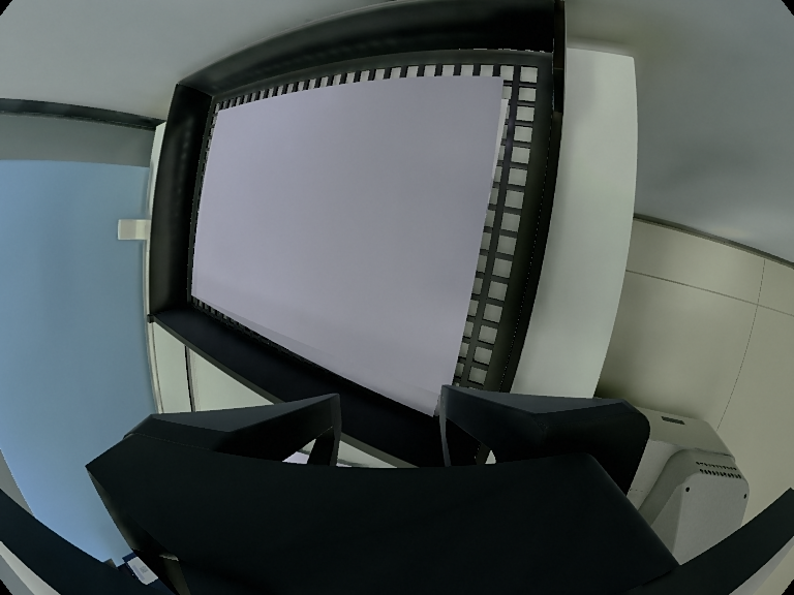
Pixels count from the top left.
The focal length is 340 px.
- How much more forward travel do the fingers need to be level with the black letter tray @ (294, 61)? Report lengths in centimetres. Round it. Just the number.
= 15
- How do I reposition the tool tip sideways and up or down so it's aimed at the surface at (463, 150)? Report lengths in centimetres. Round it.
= right by 4 / up by 11
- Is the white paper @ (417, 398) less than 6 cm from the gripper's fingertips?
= no
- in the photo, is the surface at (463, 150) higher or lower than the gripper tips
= higher
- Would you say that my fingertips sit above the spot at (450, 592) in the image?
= yes
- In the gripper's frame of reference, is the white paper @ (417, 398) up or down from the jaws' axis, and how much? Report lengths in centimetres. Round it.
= down by 5
